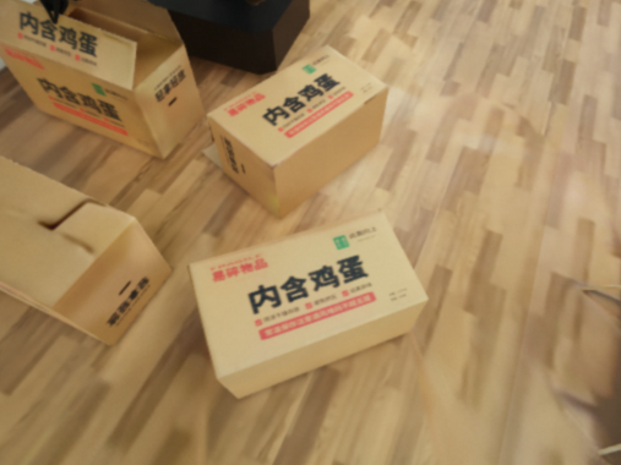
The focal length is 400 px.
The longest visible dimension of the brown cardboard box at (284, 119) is 0.68 m.
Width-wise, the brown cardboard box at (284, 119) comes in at 0.45 m.
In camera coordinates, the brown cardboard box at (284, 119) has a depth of 1.44 m.
